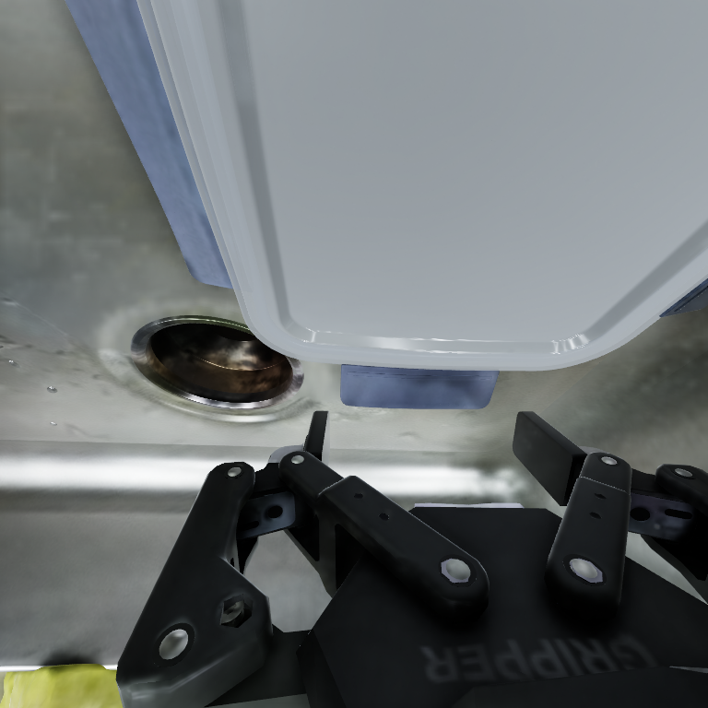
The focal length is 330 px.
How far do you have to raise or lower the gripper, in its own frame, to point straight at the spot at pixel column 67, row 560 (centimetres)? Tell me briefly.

Move the gripper 12.7 cm down.

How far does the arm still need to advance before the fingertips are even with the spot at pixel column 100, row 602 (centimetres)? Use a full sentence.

Only counting the approach direction, the spot at pixel column 100, row 602 is forward of the fingertip plane by 1.8 cm.

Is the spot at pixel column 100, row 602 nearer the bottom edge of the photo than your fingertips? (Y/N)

Y.

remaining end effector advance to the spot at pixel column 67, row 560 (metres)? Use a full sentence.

In the pointing direction, the distance still to close between the jaws and the spot at pixel column 67, row 560 is 0.035 m.

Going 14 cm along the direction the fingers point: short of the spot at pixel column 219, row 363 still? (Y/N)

N.

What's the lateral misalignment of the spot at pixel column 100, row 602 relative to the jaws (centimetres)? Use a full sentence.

The arm's lateral step to align the jaws with the spot at pixel column 100, row 602 is 19.9 cm to the left.

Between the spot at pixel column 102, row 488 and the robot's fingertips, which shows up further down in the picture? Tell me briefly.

The spot at pixel column 102, row 488 is further down in the picture.

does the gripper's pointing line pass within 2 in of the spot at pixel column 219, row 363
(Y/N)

N.

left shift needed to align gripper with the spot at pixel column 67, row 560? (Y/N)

Y.

